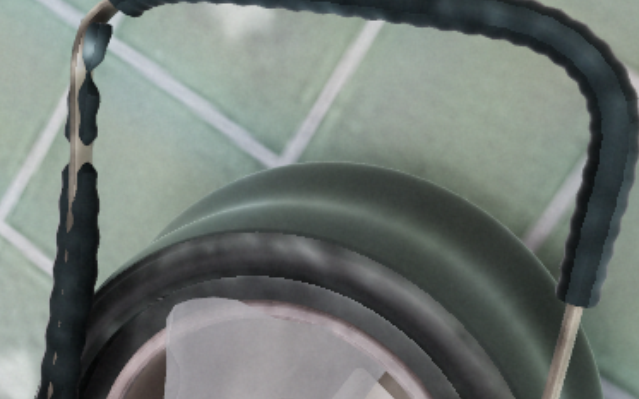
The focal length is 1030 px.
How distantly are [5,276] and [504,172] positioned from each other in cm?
11.2

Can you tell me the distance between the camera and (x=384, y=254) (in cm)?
14.5

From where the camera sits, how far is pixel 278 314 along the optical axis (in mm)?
149

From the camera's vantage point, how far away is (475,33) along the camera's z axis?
13.3cm

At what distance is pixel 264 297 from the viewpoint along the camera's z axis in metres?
0.151

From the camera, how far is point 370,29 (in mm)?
205

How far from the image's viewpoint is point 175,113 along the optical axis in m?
0.216

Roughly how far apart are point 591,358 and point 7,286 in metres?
0.126

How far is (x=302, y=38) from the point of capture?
0.208 metres

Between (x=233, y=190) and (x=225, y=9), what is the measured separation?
0.045 metres

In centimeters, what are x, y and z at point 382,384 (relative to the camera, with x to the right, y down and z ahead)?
(1.2, 3.5, 19.6)

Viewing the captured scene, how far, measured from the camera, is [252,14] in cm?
21.0

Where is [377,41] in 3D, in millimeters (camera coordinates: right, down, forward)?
(11, -31, 205)

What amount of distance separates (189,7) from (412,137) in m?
0.054

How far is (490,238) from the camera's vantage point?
0.176 m

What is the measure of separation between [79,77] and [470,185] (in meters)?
0.085

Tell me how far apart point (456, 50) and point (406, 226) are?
51 mm

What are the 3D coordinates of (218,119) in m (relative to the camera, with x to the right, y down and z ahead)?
(-0.021, -0.017, 0.214)
